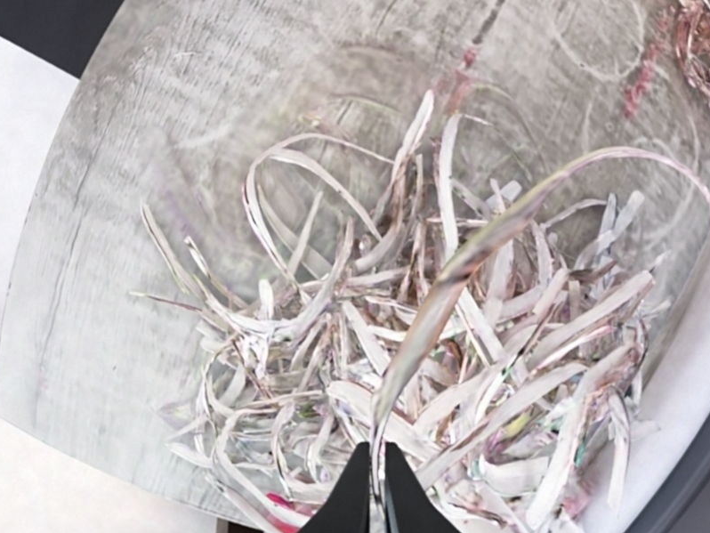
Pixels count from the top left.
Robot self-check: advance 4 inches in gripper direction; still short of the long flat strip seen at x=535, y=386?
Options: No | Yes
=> No
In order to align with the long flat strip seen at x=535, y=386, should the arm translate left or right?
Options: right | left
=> right
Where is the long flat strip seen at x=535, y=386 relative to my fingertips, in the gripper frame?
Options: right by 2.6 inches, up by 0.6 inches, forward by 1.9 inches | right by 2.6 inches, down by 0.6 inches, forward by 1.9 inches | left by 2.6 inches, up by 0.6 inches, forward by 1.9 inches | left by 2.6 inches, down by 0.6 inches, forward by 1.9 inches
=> right by 2.6 inches, down by 0.6 inches, forward by 1.9 inches
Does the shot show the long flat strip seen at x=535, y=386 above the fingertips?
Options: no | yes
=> yes
